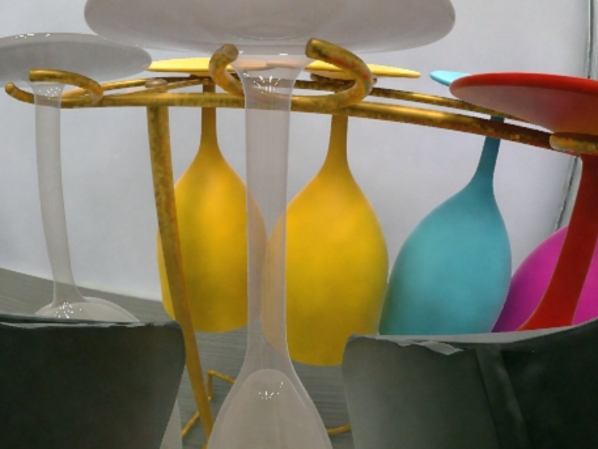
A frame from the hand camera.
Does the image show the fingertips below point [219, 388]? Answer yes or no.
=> no
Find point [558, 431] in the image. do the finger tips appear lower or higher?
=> higher
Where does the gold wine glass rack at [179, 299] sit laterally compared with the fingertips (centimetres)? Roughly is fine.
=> left by 5 cm
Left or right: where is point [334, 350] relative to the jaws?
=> right
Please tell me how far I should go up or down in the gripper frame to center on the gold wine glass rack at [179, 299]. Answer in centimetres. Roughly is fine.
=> down by 6 cm
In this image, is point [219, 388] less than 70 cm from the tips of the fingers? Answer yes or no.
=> yes
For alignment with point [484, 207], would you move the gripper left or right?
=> right
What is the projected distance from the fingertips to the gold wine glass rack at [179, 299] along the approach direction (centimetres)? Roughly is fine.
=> 9 cm
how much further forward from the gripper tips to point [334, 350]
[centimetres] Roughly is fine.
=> 8 cm
